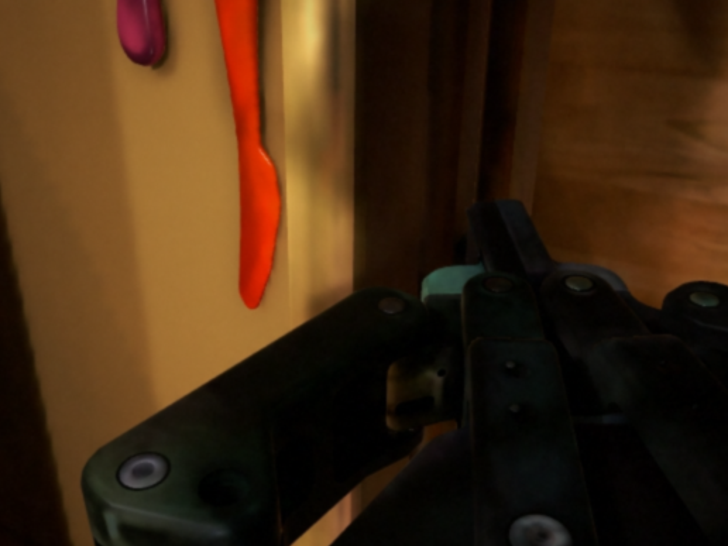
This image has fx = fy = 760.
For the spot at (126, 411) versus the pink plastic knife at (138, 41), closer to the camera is the pink plastic knife at (138, 41).
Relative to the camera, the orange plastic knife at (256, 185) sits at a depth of 12.4 inches.
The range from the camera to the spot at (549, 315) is 4.9 inches.
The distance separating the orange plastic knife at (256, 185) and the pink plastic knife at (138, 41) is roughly 3.0 inches.
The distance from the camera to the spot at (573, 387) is 5.1 inches.
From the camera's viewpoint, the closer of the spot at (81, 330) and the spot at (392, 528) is the spot at (392, 528).
